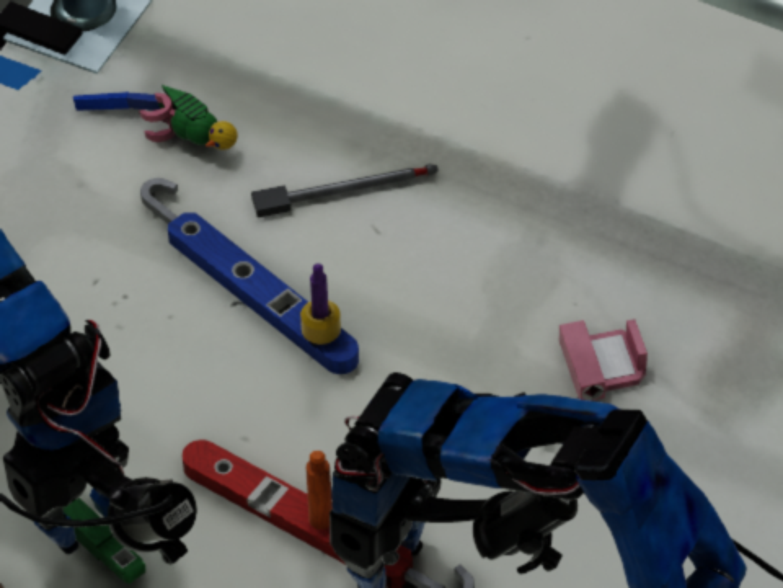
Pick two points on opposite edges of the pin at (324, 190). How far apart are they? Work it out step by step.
Real span ≈ 13.0 cm
Endpoints: (253, 205), (436, 168)
Span in pixels = √((436 - 253)² + (205 - 168)²) = 187 px
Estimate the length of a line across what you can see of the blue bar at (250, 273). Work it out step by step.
Real span ≈ 2.8 cm
Endpoints: (233, 294), (260, 263)
Span in pixels = √((260 - 233)² + (294 - 263)²) = 41 px
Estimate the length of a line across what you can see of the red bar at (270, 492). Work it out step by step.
Real span ≈ 2.7 cm
Endpoints: (259, 515), (279, 478)
Span in pixels = √((279 - 259)² + (515 - 478)²) = 42 px
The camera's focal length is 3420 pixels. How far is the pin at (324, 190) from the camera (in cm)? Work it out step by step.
Distance = focal length × real span / span in pixels = 3420 × 13.0 / 187 = 237.8 cm
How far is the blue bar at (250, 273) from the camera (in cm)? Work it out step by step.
Distance = focal length × real span / span in pixels = 3420 × 2.8 / 41 = 233.6 cm
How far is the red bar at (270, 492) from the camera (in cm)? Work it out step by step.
Distance = focal length × real span / span in pixels = 3420 × 2.7 / 42 = 219.9 cm
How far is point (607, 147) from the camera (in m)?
2.381
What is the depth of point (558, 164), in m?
2.370
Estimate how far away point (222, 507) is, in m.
2.180
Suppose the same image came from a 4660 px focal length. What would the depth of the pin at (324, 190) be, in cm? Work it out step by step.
Distance = focal length × real span / span in pixels = 4660 × 13.0 / 187 = 324.0 cm
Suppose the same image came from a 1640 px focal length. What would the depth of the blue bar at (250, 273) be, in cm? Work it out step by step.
Distance = focal length × real span / span in pixels = 1640 × 2.8 / 41 = 112.0 cm
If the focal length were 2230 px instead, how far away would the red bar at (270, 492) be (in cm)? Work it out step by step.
Distance = focal length × real span / span in pixels = 2230 × 2.7 / 42 = 143.4 cm
